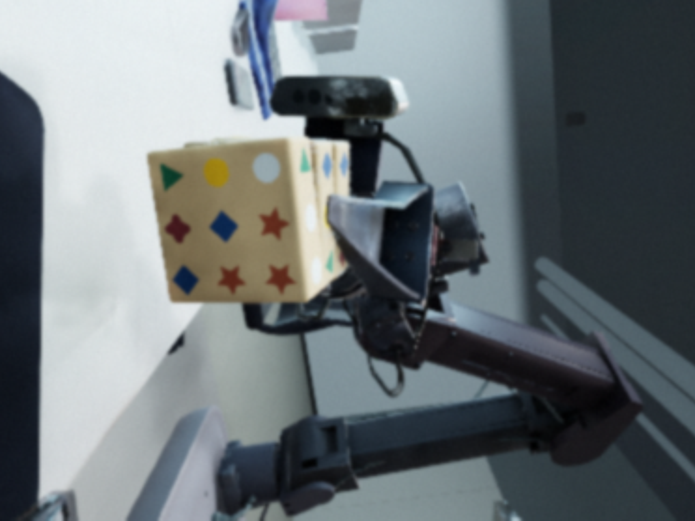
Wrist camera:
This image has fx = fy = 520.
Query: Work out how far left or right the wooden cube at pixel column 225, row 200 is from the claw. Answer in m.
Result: Left 0.032 m
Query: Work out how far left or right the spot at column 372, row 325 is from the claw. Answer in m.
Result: Right 0.027 m
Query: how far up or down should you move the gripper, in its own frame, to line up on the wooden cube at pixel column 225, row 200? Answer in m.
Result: Up 0.038 m
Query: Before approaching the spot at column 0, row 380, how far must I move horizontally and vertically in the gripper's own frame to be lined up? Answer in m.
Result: Left 0.158 m, down 0.063 m
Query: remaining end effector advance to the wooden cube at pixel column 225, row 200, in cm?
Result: 9.9 cm
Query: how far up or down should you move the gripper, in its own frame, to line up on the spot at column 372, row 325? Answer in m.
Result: Down 0.101 m
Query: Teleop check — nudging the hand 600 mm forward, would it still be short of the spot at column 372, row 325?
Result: No
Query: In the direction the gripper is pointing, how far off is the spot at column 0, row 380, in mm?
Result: 141 mm
